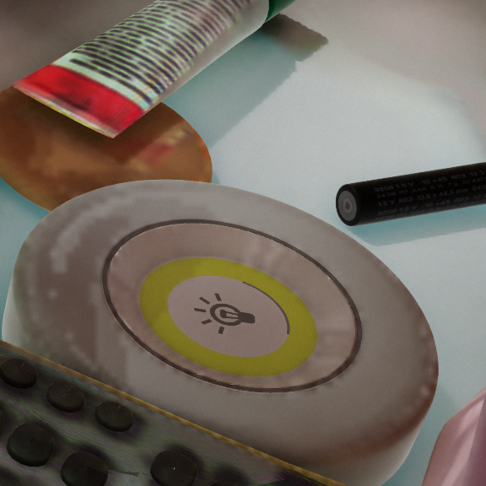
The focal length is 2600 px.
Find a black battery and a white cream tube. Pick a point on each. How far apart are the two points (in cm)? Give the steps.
Black battery: at (367, 201), depth ≈ 61.3 cm
White cream tube: at (111, 63), depth ≈ 61.9 cm
Gap in the image plane ≈ 6.9 cm
Depth gap = 61.9 - 61.3 = 0.6 cm
Distance = √(gap in the image plane² + depth gap²) = √(6.9² + 0.6²) = 6.9 cm
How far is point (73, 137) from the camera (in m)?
0.604
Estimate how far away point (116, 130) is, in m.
0.601
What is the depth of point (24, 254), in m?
0.543
